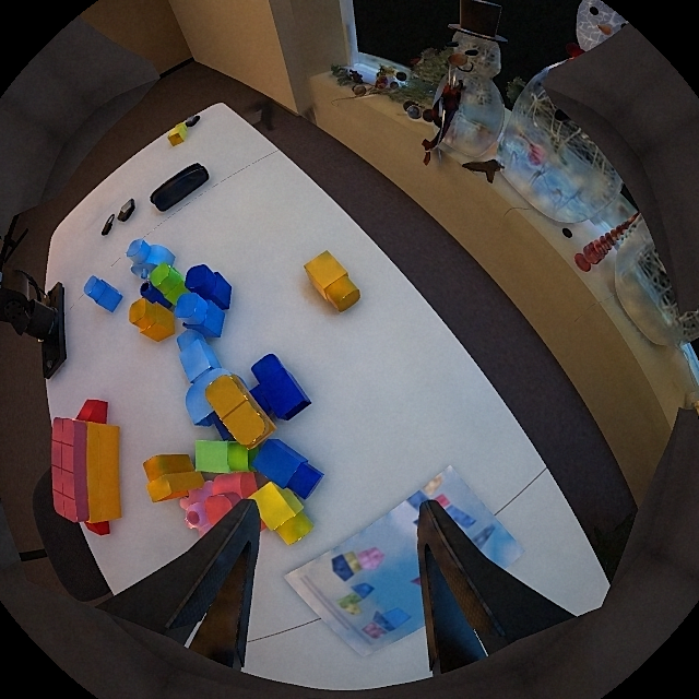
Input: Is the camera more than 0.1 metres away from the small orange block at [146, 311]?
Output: Yes.
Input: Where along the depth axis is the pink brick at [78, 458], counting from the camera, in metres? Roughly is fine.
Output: 0.22 metres.
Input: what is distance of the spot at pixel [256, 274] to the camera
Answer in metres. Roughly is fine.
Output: 0.34 metres.
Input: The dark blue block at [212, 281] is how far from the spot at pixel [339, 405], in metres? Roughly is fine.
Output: 0.19 metres.
